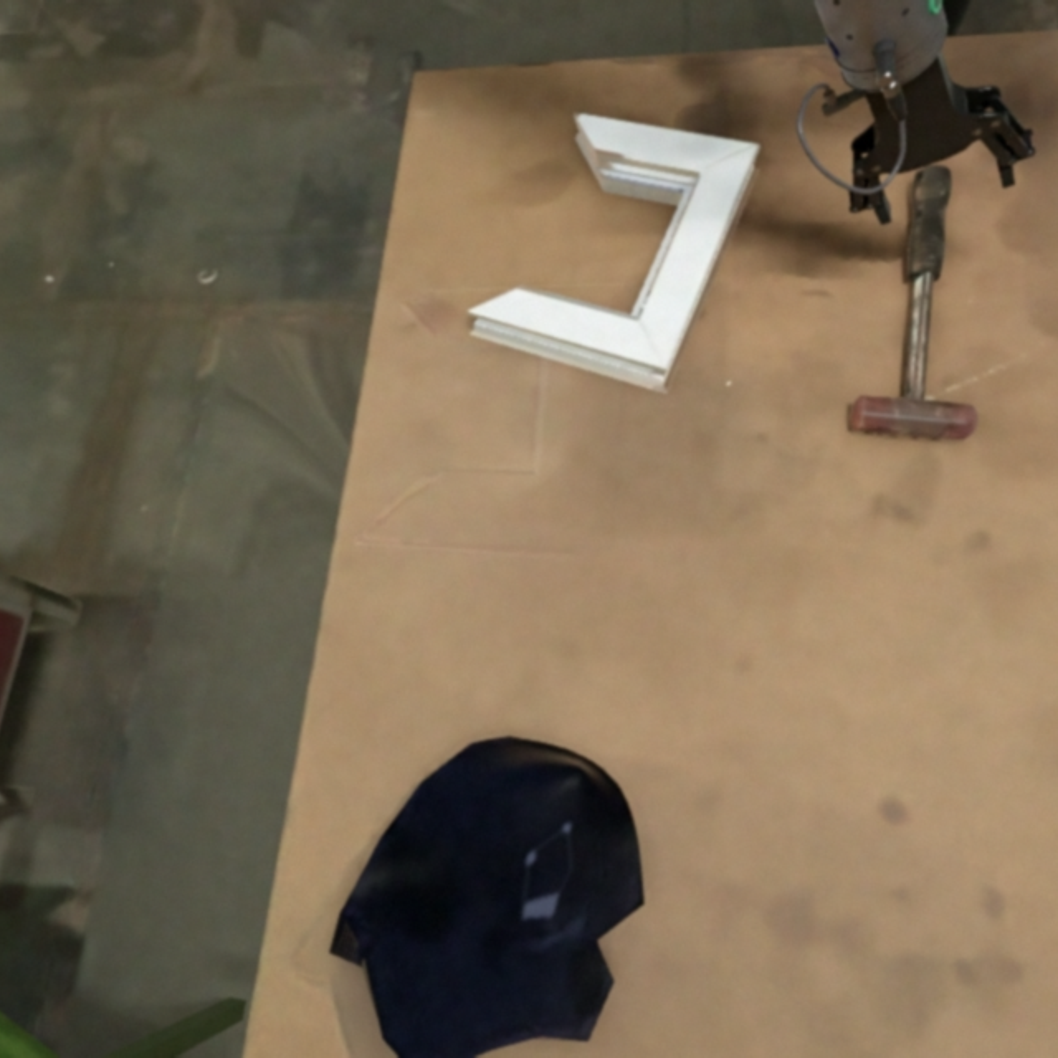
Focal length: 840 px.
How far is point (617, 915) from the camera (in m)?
0.605
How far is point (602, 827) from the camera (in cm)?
60.9
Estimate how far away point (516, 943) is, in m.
0.610
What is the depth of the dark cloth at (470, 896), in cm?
61.3
